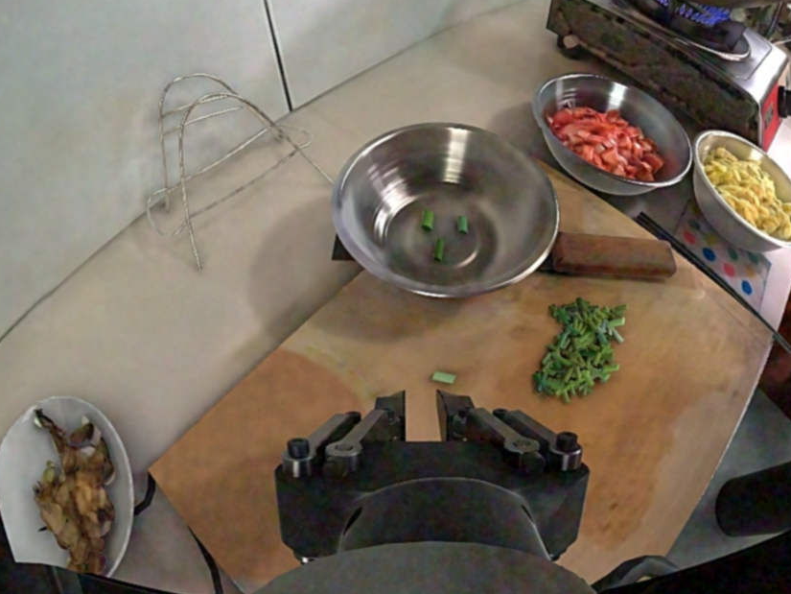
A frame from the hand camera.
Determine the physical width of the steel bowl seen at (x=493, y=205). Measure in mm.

roughly 165 mm

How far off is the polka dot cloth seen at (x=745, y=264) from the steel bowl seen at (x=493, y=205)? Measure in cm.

Close to 29.5 cm.

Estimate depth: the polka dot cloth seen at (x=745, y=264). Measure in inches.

It's 14.6 in away.

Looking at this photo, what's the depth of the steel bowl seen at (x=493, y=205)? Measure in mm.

That's 367 mm.

